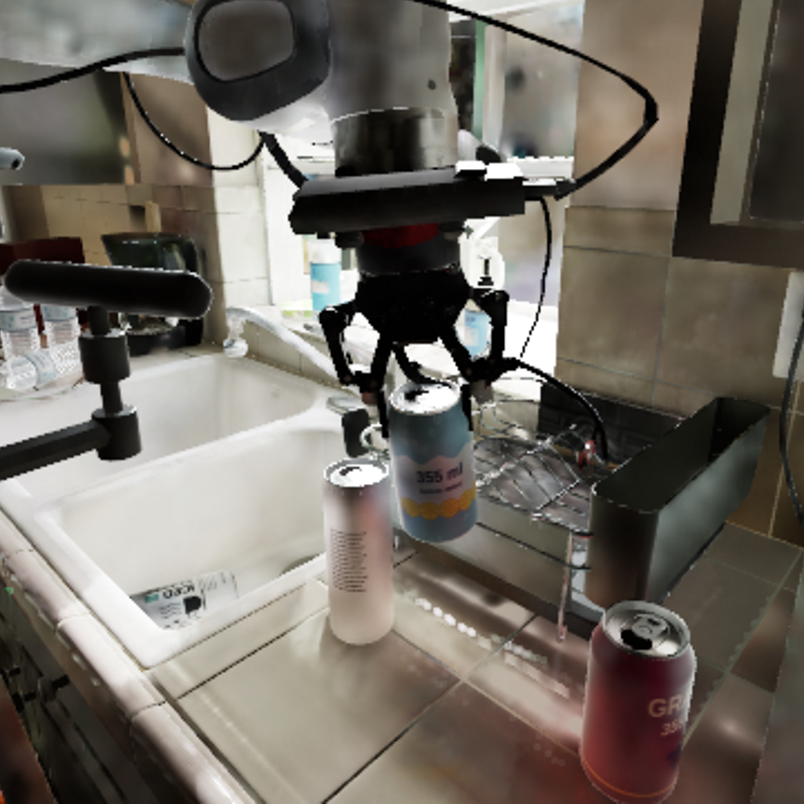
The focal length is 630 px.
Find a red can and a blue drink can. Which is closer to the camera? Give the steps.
Red can: at (651, 684), depth: about 38.1 cm
Blue drink can: at (450, 463), depth: about 46.8 cm
Depths: 38.1 < 46.8
Answer: red can
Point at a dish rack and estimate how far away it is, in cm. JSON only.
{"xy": [521, 534], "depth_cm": 55.0}
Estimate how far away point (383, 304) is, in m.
0.452
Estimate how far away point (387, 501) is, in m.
0.526
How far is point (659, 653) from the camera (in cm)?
39.0
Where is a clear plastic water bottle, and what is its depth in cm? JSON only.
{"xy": [18, 374], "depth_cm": 114.5}
